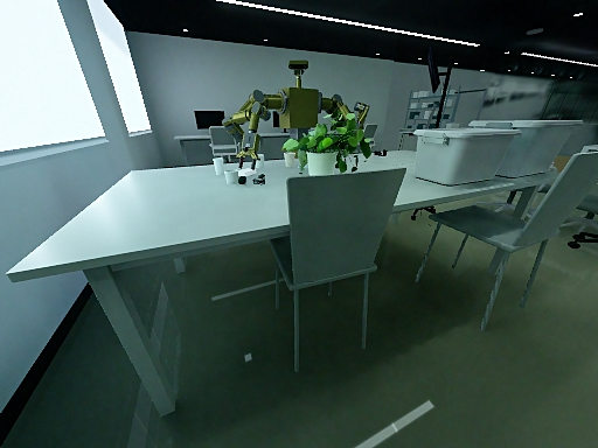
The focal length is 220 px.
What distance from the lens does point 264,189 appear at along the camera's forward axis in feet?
3.313

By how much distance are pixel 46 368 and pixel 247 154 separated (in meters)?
1.402

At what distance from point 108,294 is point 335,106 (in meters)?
2.104

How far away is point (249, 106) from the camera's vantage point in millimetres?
1511

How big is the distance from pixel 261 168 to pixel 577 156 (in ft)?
4.612

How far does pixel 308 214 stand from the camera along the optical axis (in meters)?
0.669

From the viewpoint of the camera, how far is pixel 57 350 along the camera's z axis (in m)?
1.101

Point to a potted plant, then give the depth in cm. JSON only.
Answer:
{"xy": [321, 155], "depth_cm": 112.3}

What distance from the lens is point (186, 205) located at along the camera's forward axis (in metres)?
0.826

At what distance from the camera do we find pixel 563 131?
111.3 centimetres

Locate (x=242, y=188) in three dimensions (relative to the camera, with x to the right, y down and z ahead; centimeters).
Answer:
(-26.6, -16.7, 103.0)

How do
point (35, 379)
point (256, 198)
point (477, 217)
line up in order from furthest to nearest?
point (477, 217) > point (35, 379) > point (256, 198)

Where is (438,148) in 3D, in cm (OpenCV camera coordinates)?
(64.9, -35.0, 102.0)

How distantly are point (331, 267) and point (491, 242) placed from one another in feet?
2.793

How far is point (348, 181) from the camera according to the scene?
0.646 meters

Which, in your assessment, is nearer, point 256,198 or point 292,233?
point 292,233

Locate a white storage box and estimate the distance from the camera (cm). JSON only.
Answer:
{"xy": [447, 169], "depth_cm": 100.1}

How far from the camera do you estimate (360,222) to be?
75.1 cm

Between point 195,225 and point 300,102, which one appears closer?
point 195,225
